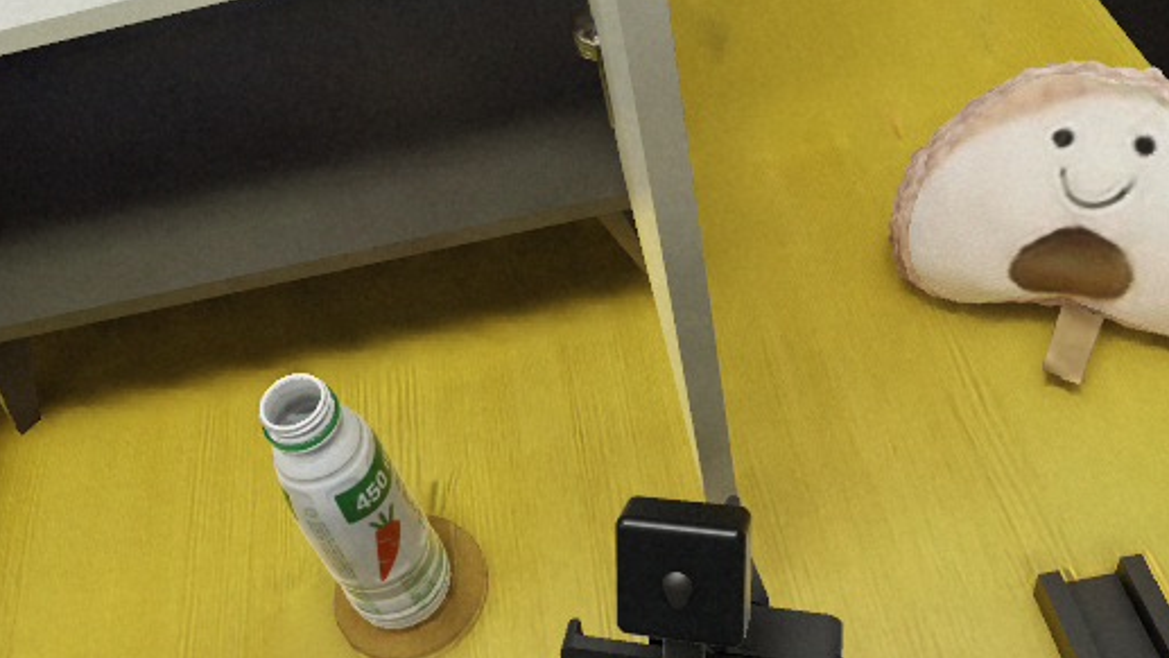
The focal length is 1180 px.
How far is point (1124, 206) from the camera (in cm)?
66.3
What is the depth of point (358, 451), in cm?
60.3
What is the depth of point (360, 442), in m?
0.606
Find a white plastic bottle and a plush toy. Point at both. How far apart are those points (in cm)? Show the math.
White plastic bottle: pixel (360, 516), depth ≈ 61.7 cm
Plush toy: pixel (1086, 195), depth ≈ 66.9 cm
Offset across the image ≈ 44.0 cm
Depth offset = 66.9 − 61.7 = 5.2 cm
Distance = √(offset across the image² + depth offset²) = √(44.0² + 5.2²) = 44.3 cm
